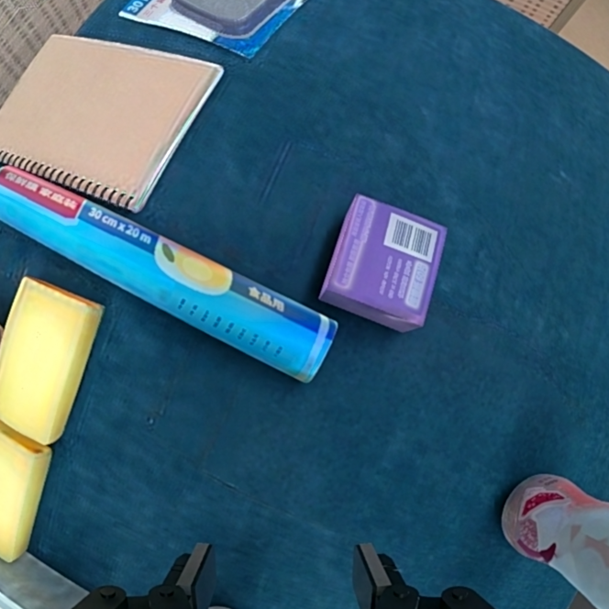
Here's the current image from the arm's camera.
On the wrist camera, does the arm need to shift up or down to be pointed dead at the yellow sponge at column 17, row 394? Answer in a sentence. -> Pointing the TCP at the yellow sponge at column 17, row 394 means moving it in the image up.
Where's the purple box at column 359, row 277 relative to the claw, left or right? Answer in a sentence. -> The side of the gripper that the purple box at column 359, row 277 is on is the right.
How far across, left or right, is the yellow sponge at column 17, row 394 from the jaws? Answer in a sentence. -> For the fingers to line up with the yellow sponge at column 17, row 394, the hand should shift 19 cm to the left.
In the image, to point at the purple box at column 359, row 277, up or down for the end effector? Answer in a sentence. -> The gripper, to aim squarely at the purple box at column 359, row 277, must move in the image up.
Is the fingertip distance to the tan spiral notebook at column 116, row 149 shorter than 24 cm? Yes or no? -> No.
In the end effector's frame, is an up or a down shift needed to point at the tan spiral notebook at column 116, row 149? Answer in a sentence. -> To aim directly at the tan spiral notebook at column 116, row 149, the end effector must shift, in its own frame, up.
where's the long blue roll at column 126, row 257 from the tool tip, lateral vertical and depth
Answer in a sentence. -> The move that takes the tool tip to the long blue roll at column 126, row 257, in its own frame, is 10 cm to the left, 15 cm up and 9 cm forward.
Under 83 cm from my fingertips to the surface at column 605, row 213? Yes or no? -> Yes.
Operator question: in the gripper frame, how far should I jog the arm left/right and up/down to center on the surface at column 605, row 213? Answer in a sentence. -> To line the gripper up with the surface at column 605, row 213 in its own frame, it should move 32 cm to the right and 22 cm up.
